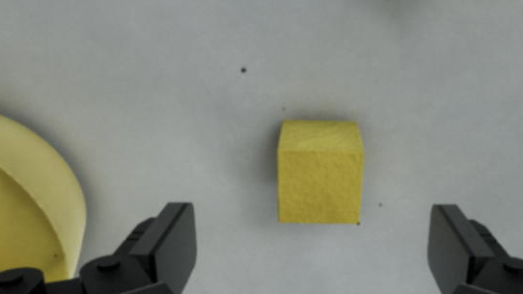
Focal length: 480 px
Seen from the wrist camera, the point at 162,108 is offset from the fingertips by 68 millimeters to the left.
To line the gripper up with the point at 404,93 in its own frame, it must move 33 millimeters up.
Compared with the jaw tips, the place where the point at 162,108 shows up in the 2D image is higher.
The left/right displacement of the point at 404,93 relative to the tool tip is 41 millimeters to the right.
